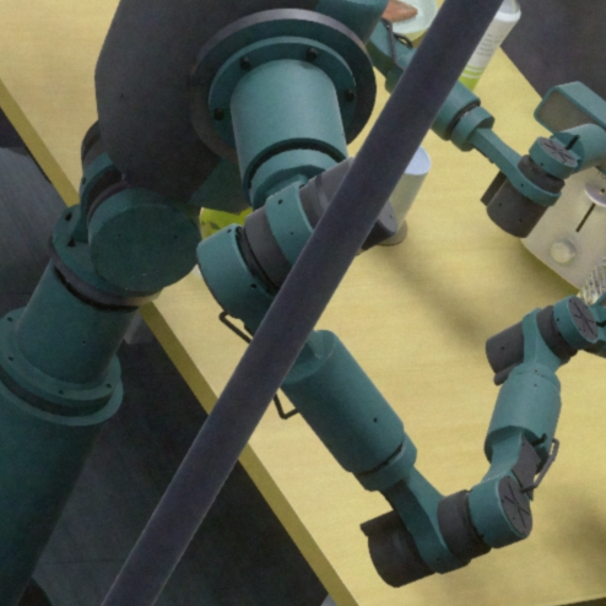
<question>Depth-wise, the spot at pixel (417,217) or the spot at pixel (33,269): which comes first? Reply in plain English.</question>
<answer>When the spot at pixel (417,217) and the spot at pixel (33,269) are compared by distance to the camera, the closer is the spot at pixel (417,217).</answer>
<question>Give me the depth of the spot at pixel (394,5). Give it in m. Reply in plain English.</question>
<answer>The spot at pixel (394,5) has a depth from the camera of 3.9 m.</answer>
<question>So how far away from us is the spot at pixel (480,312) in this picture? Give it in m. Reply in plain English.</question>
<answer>The image puts the spot at pixel (480,312) at a depth of 3.5 m.</answer>
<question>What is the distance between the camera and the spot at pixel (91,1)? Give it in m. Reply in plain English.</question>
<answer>The distance from the camera to the spot at pixel (91,1) is 3.6 m.</answer>
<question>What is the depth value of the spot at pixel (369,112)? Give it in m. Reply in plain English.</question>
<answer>From where the picture was taken, the spot at pixel (369,112) is about 2.8 m away.</answer>
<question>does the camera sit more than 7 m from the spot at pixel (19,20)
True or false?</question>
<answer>false</answer>
